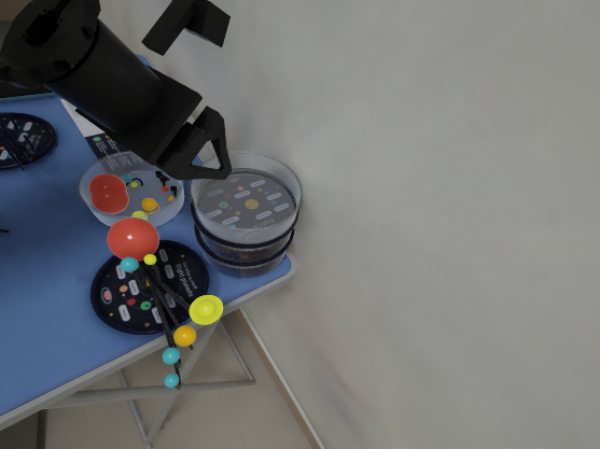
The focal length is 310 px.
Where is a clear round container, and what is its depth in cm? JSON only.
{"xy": [227, 219], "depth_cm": 36.0}
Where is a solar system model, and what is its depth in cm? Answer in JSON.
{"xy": [151, 278], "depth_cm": 34.5}
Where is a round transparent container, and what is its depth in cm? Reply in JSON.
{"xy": [250, 269], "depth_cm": 38.7}
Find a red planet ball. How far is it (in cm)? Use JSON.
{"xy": [105, 200], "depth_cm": 39.4}
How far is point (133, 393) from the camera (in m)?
0.494
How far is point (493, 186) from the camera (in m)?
0.189
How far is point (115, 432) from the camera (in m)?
0.885
